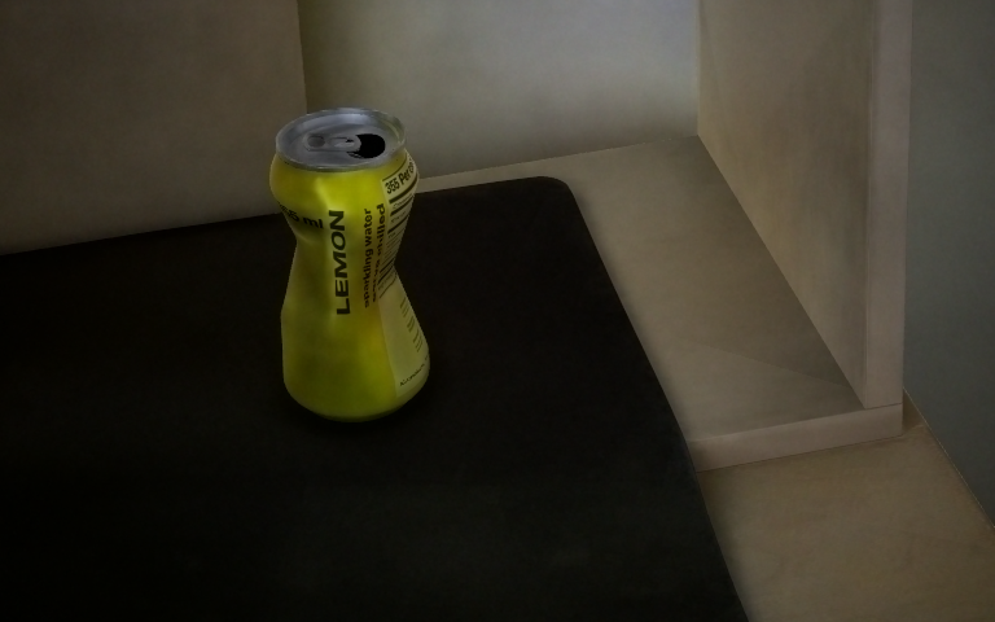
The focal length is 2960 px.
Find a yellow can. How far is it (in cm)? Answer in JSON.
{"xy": [369, 183], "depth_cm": 118.2}
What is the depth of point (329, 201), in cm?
118.0
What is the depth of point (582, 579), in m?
1.171
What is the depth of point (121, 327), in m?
1.316
